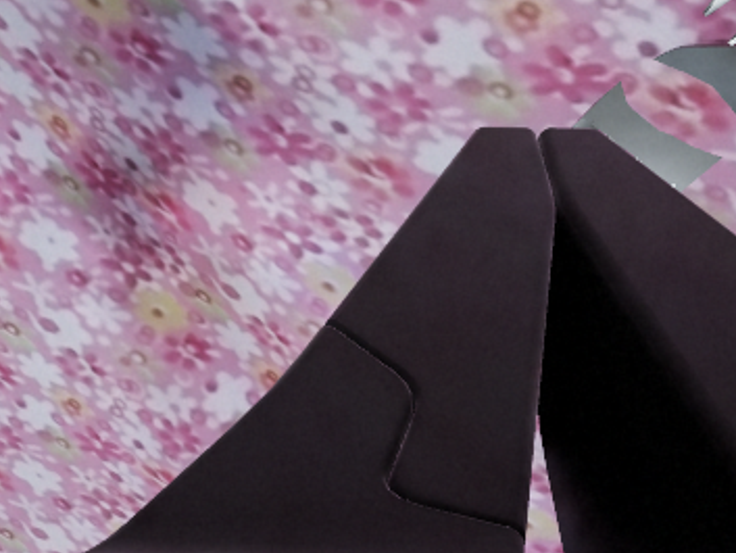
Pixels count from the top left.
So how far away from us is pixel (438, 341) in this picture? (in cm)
Approximately 7.4 centimetres.
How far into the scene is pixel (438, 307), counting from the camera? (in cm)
Approximately 7.7 centimetres.
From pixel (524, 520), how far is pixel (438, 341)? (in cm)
Approximately 1.5 centimetres.
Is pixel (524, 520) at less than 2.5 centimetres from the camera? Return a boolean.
False
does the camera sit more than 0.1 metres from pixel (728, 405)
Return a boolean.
False
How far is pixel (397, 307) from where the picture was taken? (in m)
Approximately 0.077 metres.
